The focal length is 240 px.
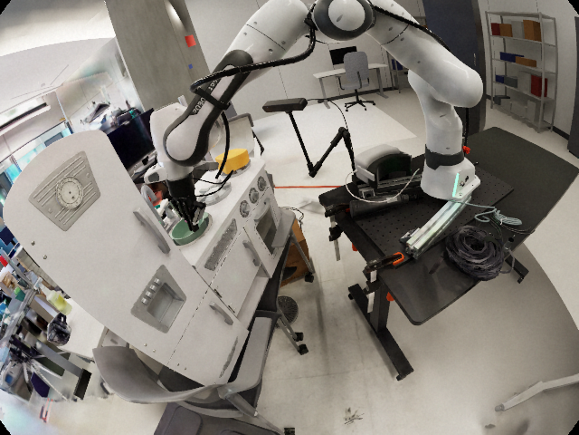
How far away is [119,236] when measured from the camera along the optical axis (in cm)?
39.3

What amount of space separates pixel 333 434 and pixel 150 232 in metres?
1.11

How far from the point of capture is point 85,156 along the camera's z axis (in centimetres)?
31.6

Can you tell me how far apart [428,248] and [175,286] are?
649 mm

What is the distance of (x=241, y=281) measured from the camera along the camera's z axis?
0.78 metres

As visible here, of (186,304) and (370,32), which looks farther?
(186,304)

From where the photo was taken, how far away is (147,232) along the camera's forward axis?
45.9 cm

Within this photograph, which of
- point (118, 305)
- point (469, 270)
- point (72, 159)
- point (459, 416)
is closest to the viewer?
point (72, 159)

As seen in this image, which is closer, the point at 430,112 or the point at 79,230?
the point at 79,230

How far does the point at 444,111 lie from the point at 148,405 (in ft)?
6.59

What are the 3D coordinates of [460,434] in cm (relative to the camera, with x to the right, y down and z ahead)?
(74.5, 94.7, 56.4)

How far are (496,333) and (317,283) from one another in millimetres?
1136

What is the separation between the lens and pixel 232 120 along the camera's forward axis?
1.96 m

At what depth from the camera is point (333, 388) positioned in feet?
3.16

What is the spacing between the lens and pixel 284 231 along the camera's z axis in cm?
95.9

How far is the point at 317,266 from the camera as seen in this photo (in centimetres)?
161.0

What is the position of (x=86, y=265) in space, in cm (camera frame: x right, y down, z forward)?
(-36.1, 8.4, 32.1)

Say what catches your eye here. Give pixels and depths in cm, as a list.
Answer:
- cabinet door (234,265): 75.4 cm
- headset (368,166): 76.3 cm
- toy fridge (83,217): 32.0 cm
